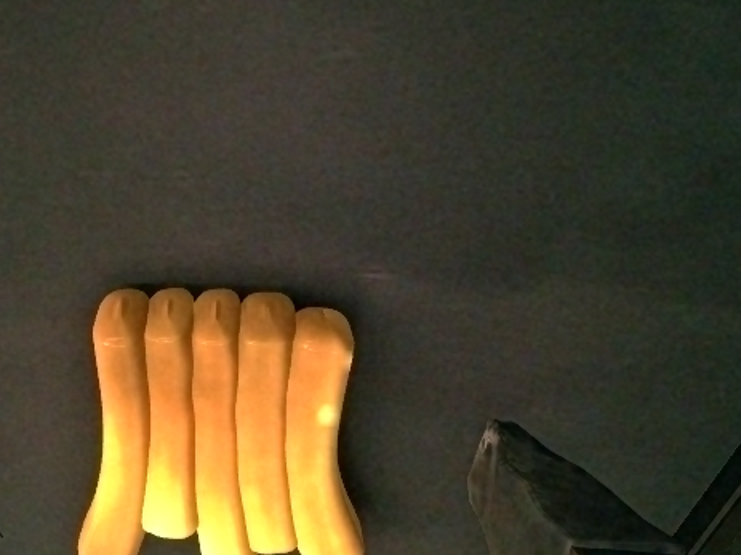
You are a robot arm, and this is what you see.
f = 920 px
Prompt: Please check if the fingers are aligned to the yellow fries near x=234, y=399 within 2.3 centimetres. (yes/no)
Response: yes

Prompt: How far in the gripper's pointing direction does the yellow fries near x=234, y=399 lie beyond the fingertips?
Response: approximately 1.9 centimetres

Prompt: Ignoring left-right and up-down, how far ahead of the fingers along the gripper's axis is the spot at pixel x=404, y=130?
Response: approximately 3.7 centimetres

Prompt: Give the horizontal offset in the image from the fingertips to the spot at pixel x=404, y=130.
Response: 2.5 centimetres to the right

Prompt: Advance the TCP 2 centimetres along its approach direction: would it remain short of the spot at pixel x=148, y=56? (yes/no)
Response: yes

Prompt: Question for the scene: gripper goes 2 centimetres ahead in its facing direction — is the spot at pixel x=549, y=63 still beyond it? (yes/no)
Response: yes

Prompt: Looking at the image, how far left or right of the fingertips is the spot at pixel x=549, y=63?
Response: 4.5 centimetres to the right

